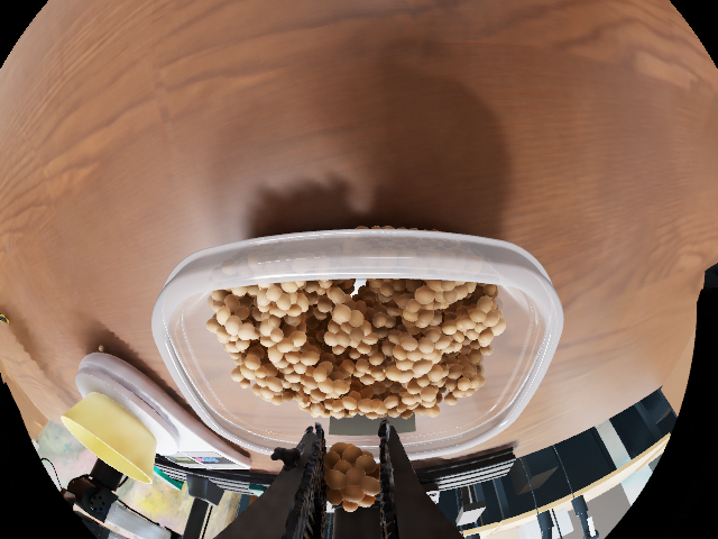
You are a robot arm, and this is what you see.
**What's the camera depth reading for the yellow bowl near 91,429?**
140 millimeters

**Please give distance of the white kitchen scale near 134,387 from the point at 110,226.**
152 millimeters

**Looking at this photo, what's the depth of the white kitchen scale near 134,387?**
189 millimeters

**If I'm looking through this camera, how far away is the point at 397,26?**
99 millimeters

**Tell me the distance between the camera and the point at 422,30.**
100 millimeters

